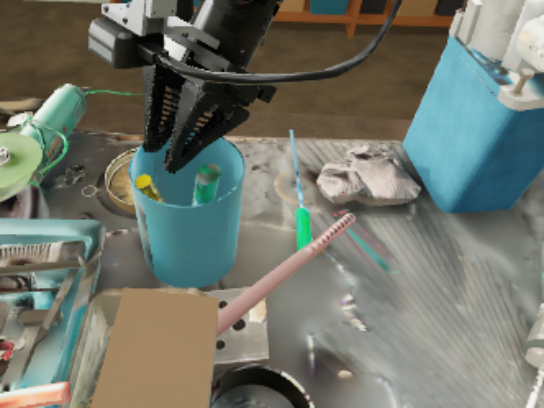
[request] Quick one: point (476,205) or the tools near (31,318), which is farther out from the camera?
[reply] point (476,205)
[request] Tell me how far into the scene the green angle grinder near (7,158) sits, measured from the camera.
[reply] 44.3 centimetres
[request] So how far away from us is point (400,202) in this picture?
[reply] 56.4 centimetres
